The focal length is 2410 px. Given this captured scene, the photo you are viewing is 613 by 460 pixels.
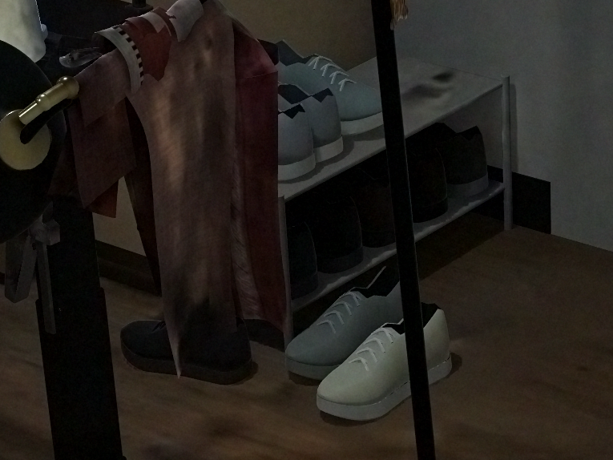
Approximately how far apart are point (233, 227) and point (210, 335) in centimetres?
11.4

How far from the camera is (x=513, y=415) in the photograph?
3.742m

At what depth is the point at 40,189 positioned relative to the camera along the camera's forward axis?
7.064 feet

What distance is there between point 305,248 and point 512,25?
1.979 ft

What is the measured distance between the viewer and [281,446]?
3.697 meters

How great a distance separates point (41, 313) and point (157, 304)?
1338 millimetres

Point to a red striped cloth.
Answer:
(185, 184)

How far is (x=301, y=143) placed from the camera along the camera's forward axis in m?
3.858

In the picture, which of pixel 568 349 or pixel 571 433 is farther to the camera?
pixel 568 349

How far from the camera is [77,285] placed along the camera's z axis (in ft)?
9.213

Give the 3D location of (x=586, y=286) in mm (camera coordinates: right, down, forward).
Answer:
(480, 97, 4126)

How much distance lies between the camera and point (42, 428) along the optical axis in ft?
12.440

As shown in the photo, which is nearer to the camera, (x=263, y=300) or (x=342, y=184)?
(x=263, y=300)

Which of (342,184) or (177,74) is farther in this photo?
(342,184)

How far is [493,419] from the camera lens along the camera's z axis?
147.03 inches

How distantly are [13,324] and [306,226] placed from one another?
1.850 feet

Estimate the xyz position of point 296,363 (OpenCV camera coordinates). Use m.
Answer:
(-0.015, 0.213, 3.848)

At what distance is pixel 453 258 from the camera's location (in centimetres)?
425.4
